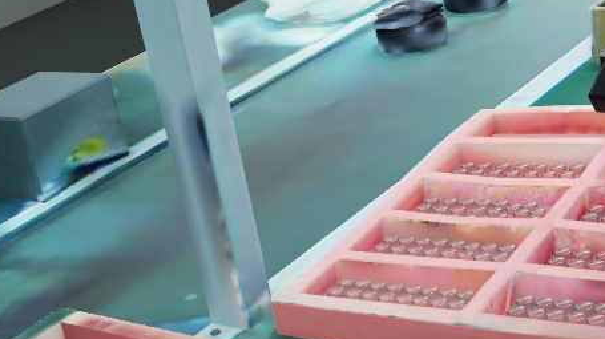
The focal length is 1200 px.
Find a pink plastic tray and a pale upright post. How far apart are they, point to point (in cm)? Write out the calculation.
Pink plastic tray: at (500, 281), depth ≈ 85.8 cm
Pale upright post: at (181, 64), depth ≈ 85.6 cm
Difference in the image plane ≈ 27.6 cm
Depth difference = 85.8 - 85.6 = 0.2 cm
Straight-line distance = √(difference in the image plane² + depth difference²) = √(27.6² + 0.2²) = 27.6 cm
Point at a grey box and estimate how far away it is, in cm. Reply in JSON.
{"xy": [36, 164], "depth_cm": 129.7}
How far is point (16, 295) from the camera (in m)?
1.126
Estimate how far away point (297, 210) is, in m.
1.158
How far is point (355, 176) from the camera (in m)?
1.204
